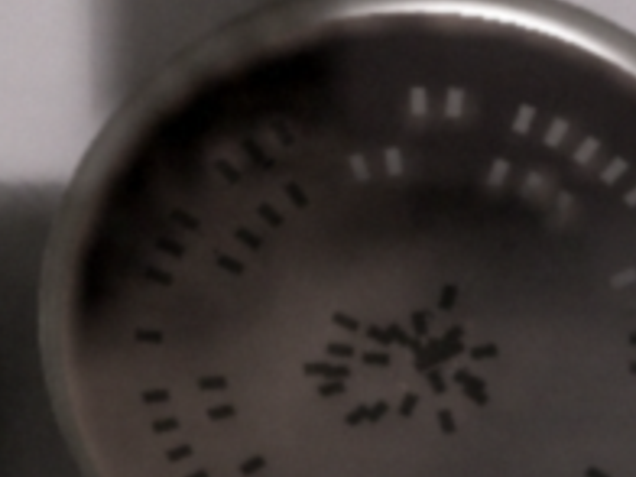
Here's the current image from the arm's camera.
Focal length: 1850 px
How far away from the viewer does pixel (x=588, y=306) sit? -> It's roughly 12.1 cm from the lens.
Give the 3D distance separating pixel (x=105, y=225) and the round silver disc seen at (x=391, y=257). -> I'd say 1.9 cm.
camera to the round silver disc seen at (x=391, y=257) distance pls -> Somewhere near 12.2 cm.
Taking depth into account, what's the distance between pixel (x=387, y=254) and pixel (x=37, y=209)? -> roughly 2.3 cm
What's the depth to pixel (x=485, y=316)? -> About 12.2 cm from the camera.
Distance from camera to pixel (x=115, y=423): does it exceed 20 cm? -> No
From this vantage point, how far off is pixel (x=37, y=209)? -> Pixel (x=37, y=209) sits about 12.6 cm away.
